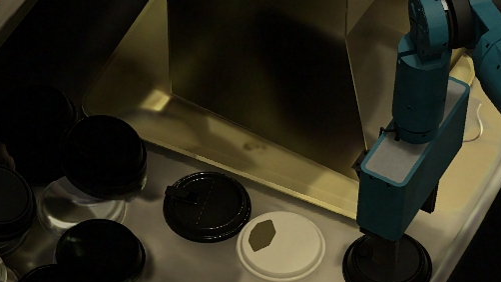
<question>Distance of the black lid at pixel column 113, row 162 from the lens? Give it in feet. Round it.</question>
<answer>8ft</answer>
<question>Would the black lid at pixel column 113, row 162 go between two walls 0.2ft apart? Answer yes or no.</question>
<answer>no</answer>
